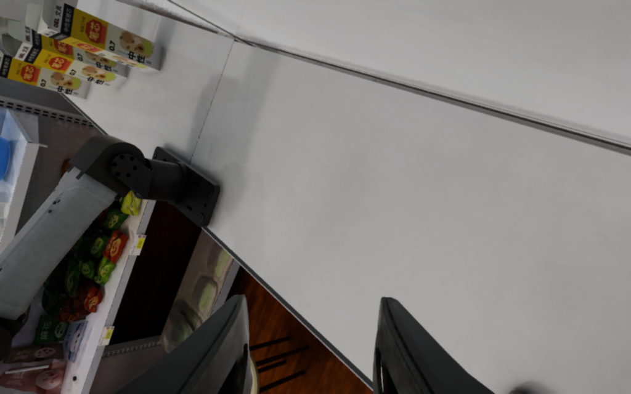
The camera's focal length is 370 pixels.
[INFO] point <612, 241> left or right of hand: Right.
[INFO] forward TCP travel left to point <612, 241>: 0.149 m.
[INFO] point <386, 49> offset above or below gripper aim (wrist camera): Up 0.048 m.
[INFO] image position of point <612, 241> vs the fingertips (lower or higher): Higher.
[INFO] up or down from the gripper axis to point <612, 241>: Down.
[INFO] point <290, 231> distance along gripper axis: 0.313 m.
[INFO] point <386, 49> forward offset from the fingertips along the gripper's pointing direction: 0.224 m.
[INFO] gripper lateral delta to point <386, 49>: Right 0.052 m.
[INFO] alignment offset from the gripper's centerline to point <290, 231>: Left 0.032 m, down 0.169 m.
